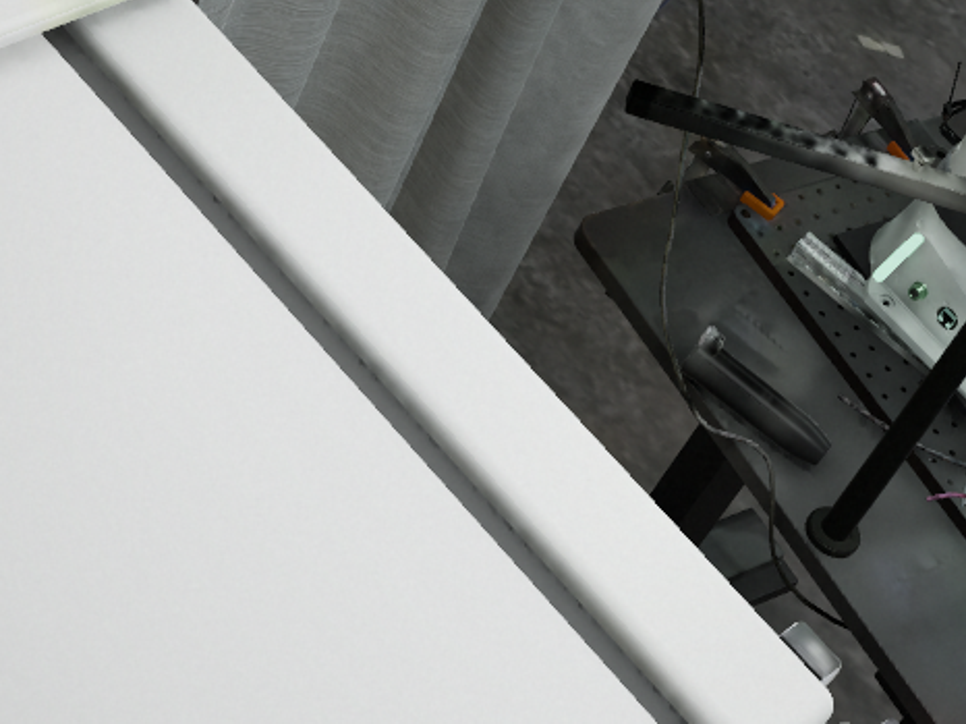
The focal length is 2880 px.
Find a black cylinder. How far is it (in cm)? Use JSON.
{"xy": [751, 399], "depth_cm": 257.7}
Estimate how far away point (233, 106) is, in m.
1.335
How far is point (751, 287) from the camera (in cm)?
272.5
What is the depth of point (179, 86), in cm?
133.1
